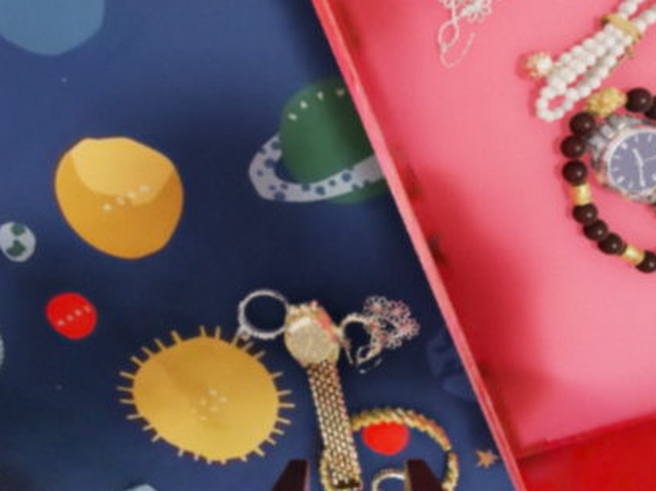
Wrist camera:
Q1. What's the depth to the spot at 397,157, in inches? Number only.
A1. 5.8

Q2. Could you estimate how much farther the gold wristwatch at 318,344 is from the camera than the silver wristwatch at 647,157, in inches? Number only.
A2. 1.6

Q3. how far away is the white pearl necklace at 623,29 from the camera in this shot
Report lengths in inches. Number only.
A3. 4.7

